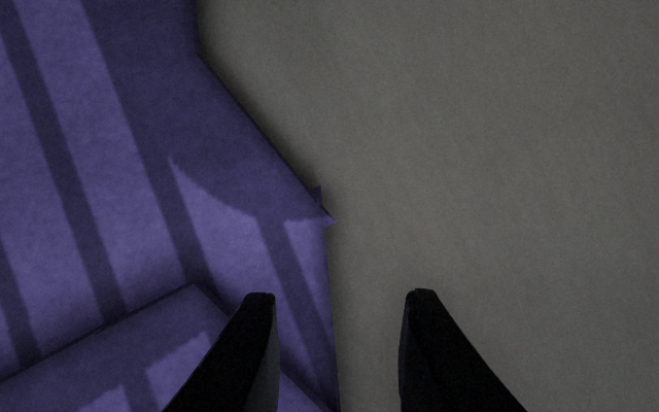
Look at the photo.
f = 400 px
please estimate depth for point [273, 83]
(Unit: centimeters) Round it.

13

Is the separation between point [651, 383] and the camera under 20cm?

Yes

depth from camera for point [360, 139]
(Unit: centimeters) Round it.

13

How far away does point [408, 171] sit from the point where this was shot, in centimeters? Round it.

13

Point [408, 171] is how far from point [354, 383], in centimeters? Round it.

7

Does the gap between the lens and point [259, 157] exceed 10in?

No

